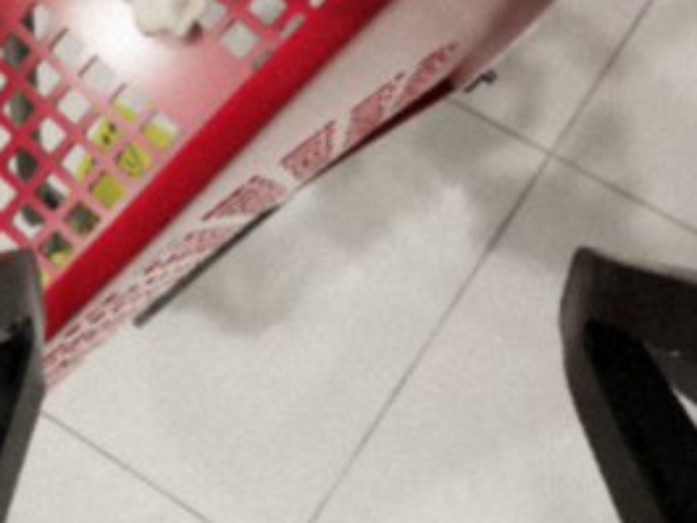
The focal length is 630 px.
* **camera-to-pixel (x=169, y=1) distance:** 0.35 meters
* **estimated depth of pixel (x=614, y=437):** 0.09 meters
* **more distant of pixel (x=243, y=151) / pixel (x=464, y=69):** pixel (x=464, y=69)
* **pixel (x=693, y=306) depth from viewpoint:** 0.08 meters
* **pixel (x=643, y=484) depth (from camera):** 0.09 meters
